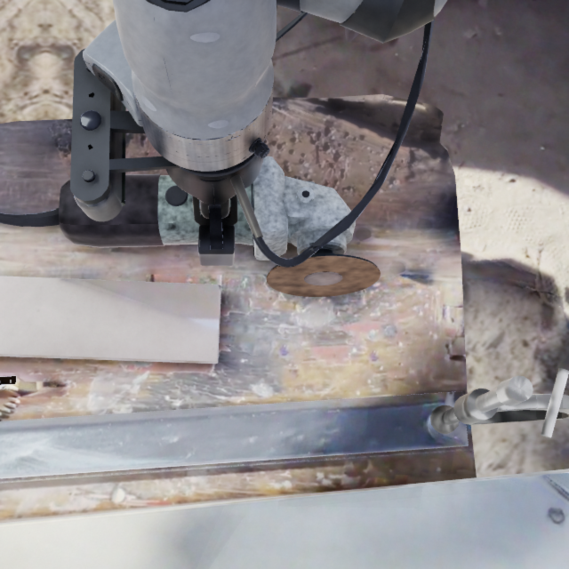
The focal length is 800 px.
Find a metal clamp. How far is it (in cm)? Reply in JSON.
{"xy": [517, 388], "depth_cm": 52.7}
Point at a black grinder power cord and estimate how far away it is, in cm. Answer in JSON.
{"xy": [48, 219], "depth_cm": 70.2}
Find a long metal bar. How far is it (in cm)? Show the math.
Position in the image: (259, 439)
Opposite edges: (230, 406), (234, 462)
Span in the image = √((234 − 230)² + (462 − 406)²) = 56 px
Real span ≈ 4.8 cm
Distance from the camera = focal length × real span ÷ span in the image = 800 × 4.8 ÷ 56 = 68.6 cm
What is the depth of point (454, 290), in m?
0.750
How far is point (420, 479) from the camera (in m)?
0.713
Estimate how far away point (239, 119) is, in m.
0.479
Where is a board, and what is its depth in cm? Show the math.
Position in the image: (28, 311)
Opposite edges: (107, 360), (110, 280)
Span in the image = √((110 − 107)² + (360 − 280)²) = 80 px
Real span ≈ 7.1 cm
Distance from the camera = focal length × real span ÷ span in the image = 800 × 7.1 ÷ 80 = 71.0 cm
